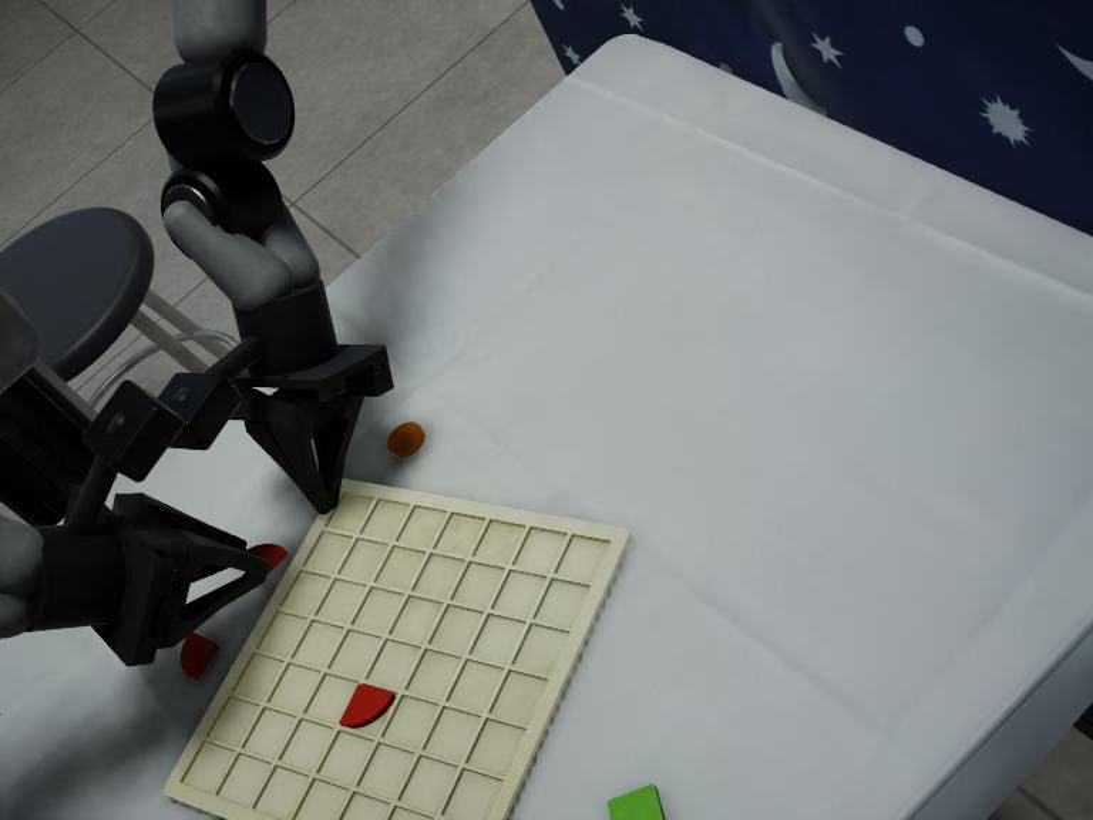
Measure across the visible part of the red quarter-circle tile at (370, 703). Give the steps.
Physical span ≈ 2.4 cm
Edge pixels: (358, 728), (378, 689)
Apparent span = sqrt((378 - 358)^2 + (728 - 689)^2) = 44 px
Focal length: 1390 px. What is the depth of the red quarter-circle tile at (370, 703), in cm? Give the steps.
Depth = focal length * physical span / apparent span = 1390 * 2.4 / 44 = 75.8 cm
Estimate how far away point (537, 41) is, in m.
2.496
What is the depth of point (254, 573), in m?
0.826
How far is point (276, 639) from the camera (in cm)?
84.4
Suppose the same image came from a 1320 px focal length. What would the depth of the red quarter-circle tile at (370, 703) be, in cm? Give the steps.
Depth = focal length * physical span / apparent span = 1320 * 2.4 / 44 = 72.0 cm
